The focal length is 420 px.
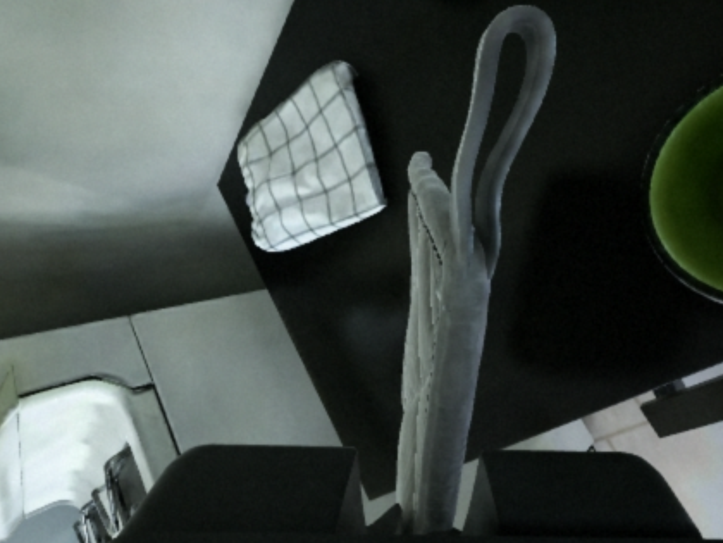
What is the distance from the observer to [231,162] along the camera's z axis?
643 mm

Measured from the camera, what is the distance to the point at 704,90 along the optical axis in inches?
5.34

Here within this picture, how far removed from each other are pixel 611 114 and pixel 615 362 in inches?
6.60

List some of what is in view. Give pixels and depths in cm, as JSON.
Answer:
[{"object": "grey quilted mat", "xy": [429, 469], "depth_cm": 9.1}, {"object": "white checked towel", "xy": [327, 154], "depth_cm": 45.8}]

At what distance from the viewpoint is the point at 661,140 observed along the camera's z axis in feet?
0.485

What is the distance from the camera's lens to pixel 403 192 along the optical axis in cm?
40.1

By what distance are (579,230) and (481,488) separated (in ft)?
0.915

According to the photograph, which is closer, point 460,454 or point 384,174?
point 460,454

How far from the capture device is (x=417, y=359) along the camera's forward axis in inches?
5.47

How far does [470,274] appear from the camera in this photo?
3.11 inches

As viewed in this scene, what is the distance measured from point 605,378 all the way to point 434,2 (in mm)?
323

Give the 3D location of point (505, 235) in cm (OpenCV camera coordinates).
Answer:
(11.7, -2.9, 32.4)

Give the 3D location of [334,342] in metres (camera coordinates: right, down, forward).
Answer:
(-0.027, 0.086, 0.522)

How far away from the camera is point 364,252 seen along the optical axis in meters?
0.457

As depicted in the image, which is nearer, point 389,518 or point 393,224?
point 389,518

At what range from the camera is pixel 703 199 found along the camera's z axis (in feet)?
0.693

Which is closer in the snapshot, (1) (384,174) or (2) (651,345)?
(2) (651,345)

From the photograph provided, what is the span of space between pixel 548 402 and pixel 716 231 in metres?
0.174
